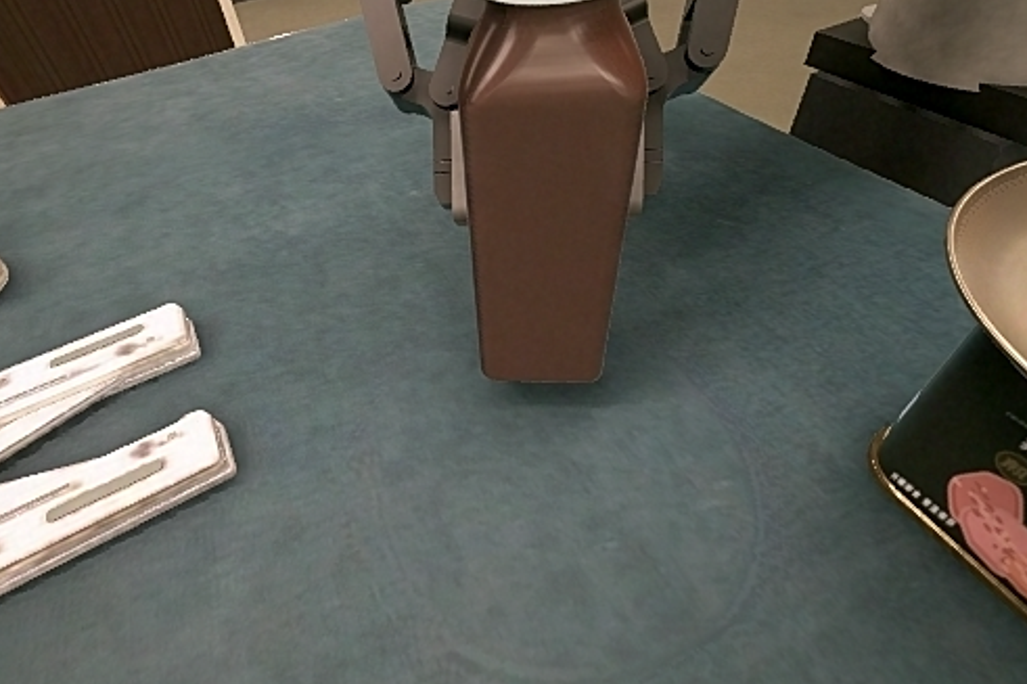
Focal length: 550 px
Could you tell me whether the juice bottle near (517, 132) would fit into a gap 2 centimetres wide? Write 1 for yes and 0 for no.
0
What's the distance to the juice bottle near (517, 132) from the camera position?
About 15.0 centimetres
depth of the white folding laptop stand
About 20.2 centimetres
